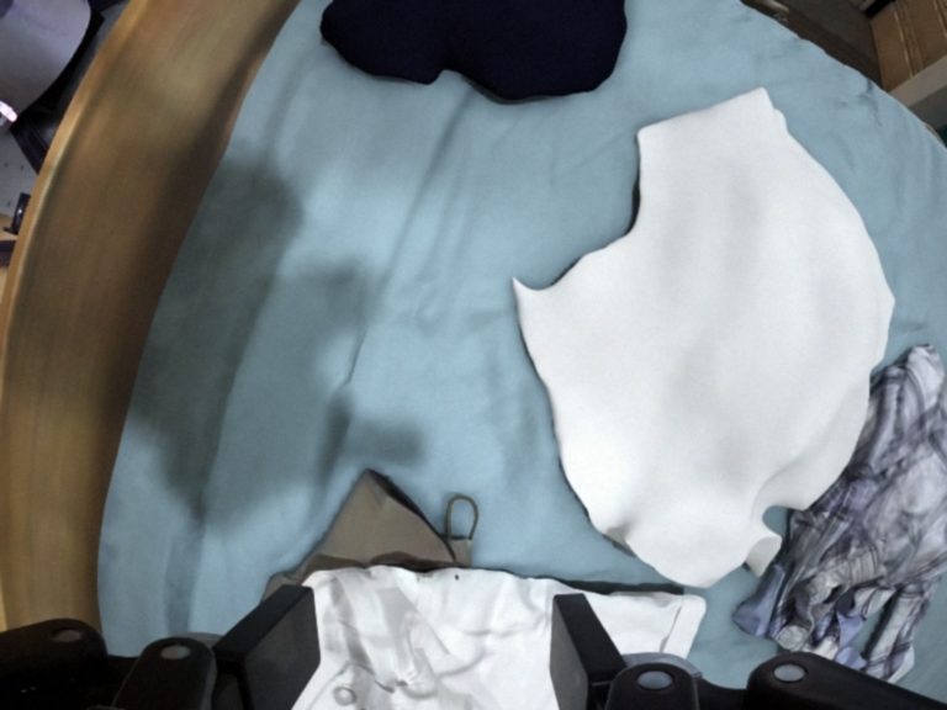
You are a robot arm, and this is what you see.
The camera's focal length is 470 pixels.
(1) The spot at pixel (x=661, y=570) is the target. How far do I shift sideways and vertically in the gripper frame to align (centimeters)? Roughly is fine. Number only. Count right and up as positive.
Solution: [14, -6]
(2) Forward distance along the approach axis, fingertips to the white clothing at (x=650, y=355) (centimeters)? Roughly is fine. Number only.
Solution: 21
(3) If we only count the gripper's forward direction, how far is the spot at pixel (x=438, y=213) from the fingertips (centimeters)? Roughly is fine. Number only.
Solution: 23
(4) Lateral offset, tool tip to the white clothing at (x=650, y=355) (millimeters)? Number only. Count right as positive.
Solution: 136
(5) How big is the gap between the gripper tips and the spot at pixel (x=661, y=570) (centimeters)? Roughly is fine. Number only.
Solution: 26
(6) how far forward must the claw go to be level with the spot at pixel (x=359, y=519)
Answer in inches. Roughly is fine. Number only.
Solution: 9
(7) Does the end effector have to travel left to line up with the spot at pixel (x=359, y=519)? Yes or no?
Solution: Yes
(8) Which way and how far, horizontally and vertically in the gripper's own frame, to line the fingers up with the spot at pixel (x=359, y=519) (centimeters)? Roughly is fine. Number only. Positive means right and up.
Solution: [-7, -3]
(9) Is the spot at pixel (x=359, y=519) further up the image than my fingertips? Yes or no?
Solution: Yes
